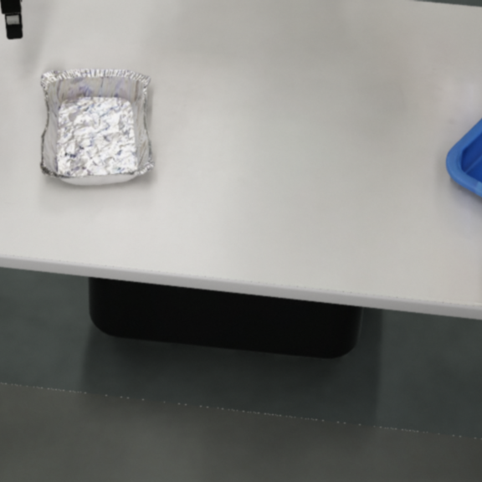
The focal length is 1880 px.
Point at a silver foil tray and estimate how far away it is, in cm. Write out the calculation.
Pixel: (104, 122)
Edge pixels: (45, 126), (147, 126)
Apparent span = 147 - 45 = 102 px
True span ≈ 14.2 cm
Distance from the camera = focal length · true span / apparent span = 1880 · 14.2 / 102 = 261.7 cm
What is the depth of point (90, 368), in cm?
332.7
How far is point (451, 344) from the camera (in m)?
3.37
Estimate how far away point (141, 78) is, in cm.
267.7
